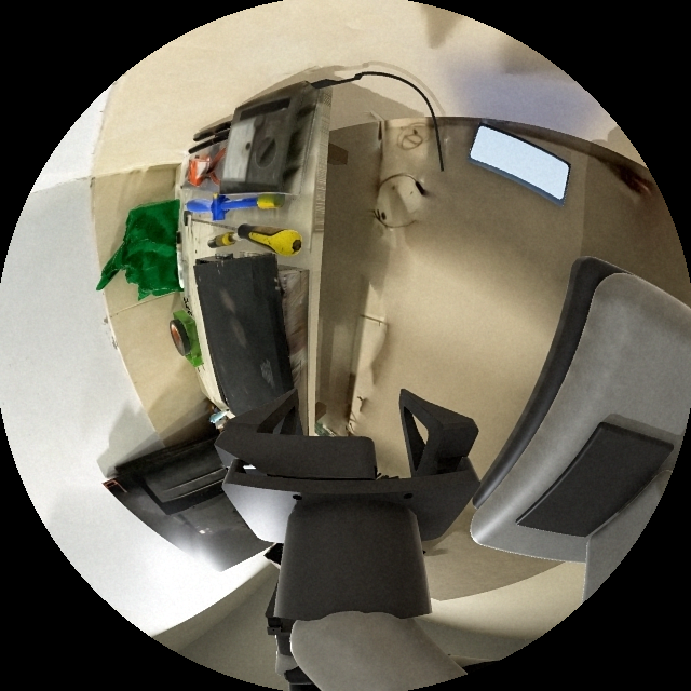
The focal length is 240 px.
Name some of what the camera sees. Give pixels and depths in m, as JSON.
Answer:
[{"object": "white-topped rectangular block", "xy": [543, 176], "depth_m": 0.201}, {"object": "green bag", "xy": [151, 231], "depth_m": 0.390}, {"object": "grey analog multimeter", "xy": [266, 157], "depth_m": 0.215}]

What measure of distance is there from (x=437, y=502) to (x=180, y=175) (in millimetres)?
699

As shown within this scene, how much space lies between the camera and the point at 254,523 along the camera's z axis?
8.8cm

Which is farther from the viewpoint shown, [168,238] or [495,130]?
[168,238]

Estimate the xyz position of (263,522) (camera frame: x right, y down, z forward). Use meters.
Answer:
(-0.038, 0.081, 0.086)

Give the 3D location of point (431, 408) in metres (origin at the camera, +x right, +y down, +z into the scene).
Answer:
(0.047, 0.035, 0.124)

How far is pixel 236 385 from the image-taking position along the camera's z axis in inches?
16.58

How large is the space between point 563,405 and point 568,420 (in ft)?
0.06

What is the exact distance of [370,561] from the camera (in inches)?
2.05

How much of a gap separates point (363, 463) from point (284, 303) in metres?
0.22

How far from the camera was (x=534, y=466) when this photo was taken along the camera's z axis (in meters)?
0.20

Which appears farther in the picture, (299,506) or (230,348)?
(230,348)

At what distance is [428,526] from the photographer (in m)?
0.09

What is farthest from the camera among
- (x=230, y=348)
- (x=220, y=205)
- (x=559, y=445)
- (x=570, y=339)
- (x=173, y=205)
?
(x=173, y=205)

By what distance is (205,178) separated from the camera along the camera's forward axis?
12.72 inches

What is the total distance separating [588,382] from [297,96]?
0.42m

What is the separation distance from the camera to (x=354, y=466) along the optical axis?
82 millimetres

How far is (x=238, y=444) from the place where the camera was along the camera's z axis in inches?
3.62
